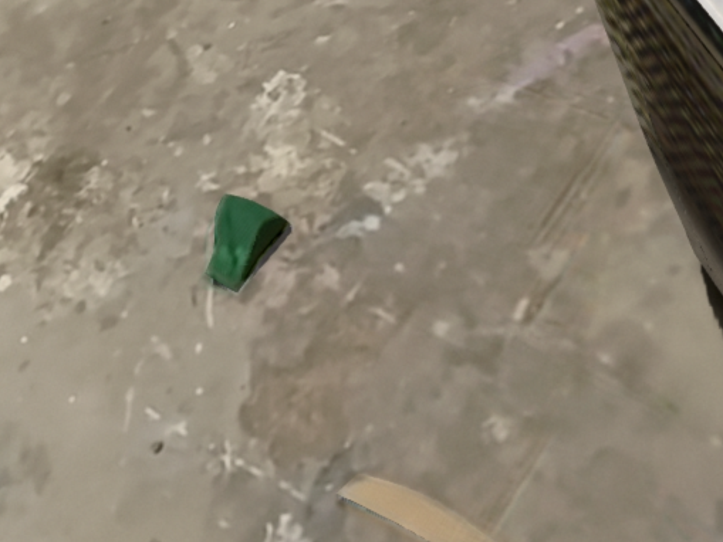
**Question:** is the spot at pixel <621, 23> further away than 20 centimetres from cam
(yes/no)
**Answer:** yes

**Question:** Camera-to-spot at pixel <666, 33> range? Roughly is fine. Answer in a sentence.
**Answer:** The depth is 35 centimetres.

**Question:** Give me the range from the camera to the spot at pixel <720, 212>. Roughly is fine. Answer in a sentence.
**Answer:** The depth is 42 centimetres.

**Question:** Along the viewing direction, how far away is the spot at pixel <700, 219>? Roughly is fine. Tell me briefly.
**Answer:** Estimated at 48 centimetres.

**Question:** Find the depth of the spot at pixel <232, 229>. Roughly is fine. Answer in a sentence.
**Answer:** It's about 71 centimetres away.

